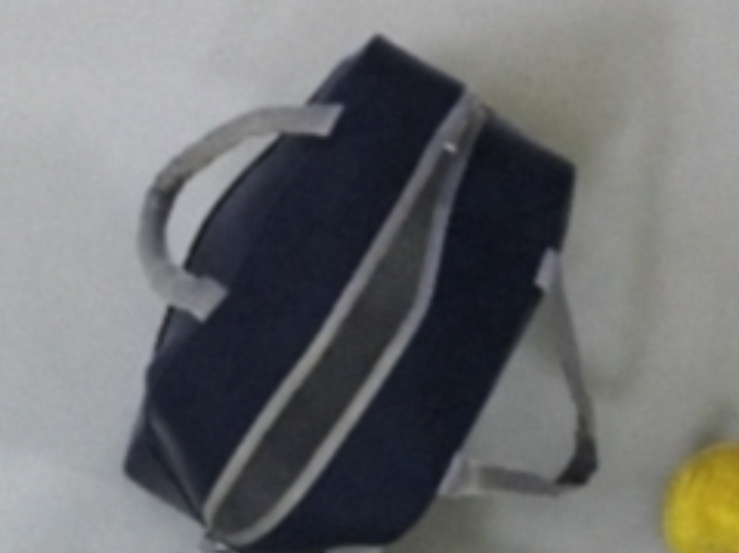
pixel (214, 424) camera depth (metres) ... 2.6
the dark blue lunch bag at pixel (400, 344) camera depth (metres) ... 2.6
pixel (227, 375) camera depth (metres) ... 2.6
